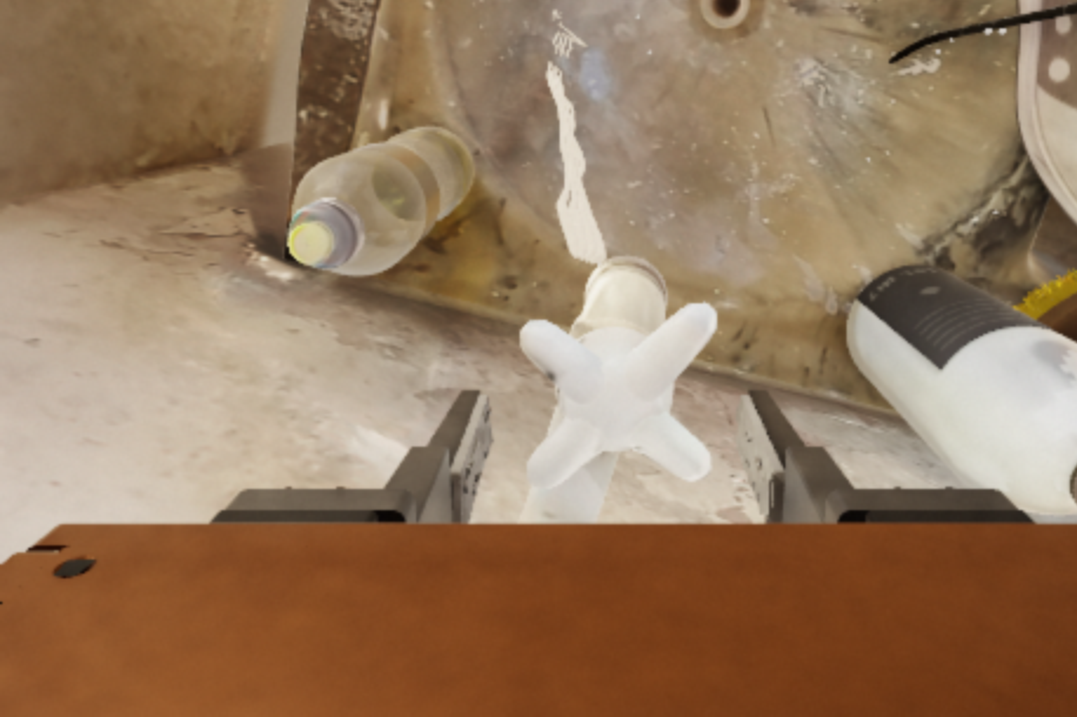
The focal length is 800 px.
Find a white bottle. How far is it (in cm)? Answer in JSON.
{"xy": [1017, 443], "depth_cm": 37.5}
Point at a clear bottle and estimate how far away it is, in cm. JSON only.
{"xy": [410, 200], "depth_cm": 35.6}
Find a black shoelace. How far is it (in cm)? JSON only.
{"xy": [1024, 17], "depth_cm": 50.0}
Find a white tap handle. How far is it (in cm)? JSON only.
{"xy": [610, 367], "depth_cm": 19.2}
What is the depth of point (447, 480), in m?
0.149
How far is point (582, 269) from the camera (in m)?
0.562
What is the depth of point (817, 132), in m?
0.665
